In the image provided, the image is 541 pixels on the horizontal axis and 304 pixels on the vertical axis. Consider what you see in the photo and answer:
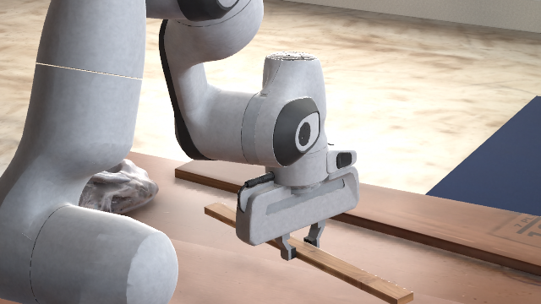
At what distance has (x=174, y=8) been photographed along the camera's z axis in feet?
4.83

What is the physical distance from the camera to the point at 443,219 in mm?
2334

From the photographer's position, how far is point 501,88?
130.96 inches

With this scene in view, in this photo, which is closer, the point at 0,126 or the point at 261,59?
the point at 0,126

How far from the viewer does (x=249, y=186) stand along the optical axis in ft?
6.24

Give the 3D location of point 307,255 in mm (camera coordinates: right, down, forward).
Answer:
(51, 145, 1969)

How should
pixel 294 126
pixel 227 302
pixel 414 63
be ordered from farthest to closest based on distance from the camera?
pixel 414 63 → pixel 227 302 → pixel 294 126

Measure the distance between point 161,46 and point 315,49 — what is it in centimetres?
193.6

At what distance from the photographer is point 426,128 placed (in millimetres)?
3076

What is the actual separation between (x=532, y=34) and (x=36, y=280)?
2549mm

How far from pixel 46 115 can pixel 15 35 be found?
2.45 metres

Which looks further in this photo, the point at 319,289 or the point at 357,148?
the point at 357,148

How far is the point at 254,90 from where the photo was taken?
10.950ft

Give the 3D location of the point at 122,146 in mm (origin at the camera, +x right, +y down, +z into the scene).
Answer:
(-149, -6, 1426)

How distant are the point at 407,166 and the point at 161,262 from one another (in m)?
1.53

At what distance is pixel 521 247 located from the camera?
2.23 meters

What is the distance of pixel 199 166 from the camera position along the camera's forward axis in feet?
8.45

